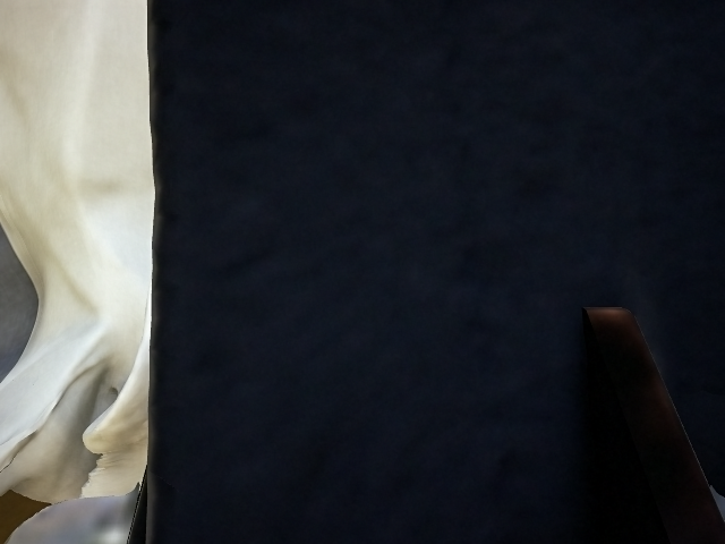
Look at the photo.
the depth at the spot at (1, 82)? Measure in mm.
207 mm

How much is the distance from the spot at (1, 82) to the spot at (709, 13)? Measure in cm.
18.9 cm

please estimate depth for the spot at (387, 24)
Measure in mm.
87 mm

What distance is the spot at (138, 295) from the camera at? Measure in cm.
20.2 cm

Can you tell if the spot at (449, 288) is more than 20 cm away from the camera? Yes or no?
No

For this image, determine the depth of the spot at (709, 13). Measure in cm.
9.9 cm

